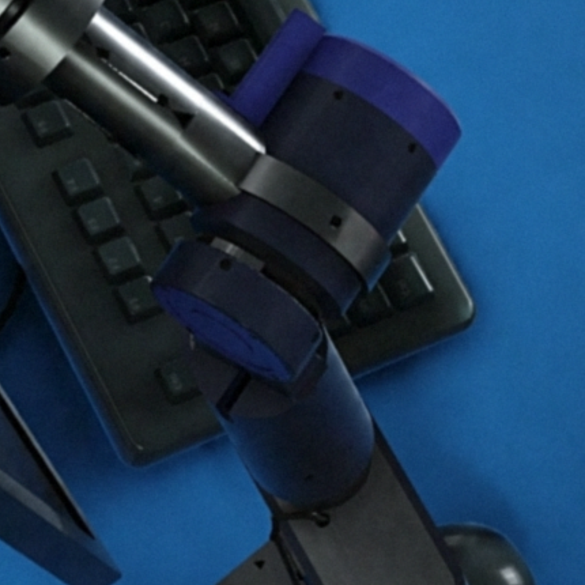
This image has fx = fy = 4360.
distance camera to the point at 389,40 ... 1.85 meters
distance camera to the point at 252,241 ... 1.41 meters
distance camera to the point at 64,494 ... 1.65 meters
